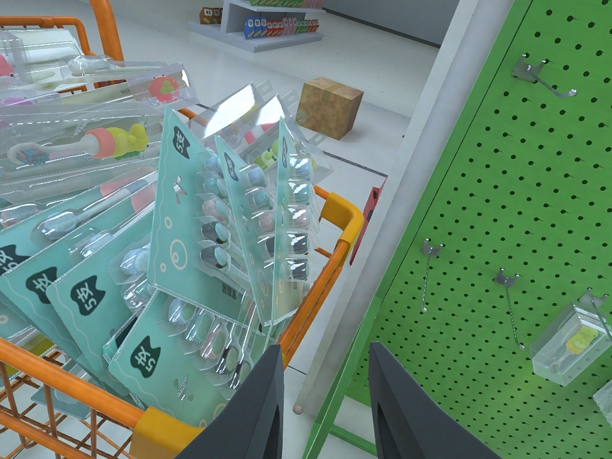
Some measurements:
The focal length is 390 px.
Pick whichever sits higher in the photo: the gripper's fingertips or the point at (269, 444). The gripper's fingertips
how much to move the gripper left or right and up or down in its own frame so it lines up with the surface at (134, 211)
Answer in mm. 133 mm left, then 38 mm down
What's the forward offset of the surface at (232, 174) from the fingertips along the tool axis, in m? 0.16 m
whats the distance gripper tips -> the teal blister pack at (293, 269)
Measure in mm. 148 mm
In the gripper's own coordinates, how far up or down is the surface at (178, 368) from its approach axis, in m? 0.10 m down
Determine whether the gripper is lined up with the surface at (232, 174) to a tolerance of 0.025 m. No
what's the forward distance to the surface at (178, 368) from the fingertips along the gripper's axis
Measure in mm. 96 mm
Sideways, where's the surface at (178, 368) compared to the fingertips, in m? 0.08 m left
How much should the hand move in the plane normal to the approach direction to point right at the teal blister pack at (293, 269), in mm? 14 mm left, then 57 mm down
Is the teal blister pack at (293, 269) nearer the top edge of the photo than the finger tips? Yes
